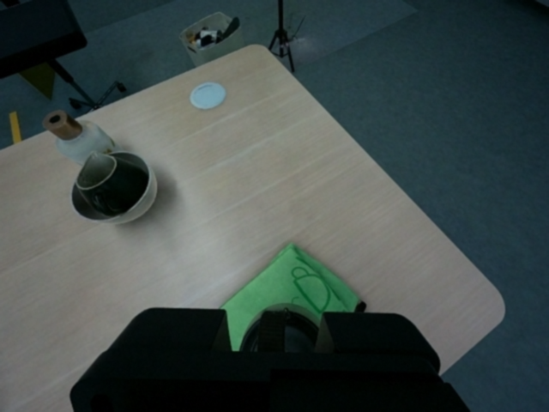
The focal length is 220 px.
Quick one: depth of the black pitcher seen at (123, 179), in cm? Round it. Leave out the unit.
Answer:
30
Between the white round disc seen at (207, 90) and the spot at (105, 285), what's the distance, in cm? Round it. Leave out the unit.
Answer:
41
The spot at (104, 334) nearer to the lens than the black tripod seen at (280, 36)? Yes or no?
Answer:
Yes.
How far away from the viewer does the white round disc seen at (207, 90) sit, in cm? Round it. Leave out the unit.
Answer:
47
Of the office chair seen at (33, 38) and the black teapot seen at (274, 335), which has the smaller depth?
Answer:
black teapot
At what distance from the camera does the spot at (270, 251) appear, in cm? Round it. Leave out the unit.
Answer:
33
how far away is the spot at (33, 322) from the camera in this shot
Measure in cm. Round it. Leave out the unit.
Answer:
31
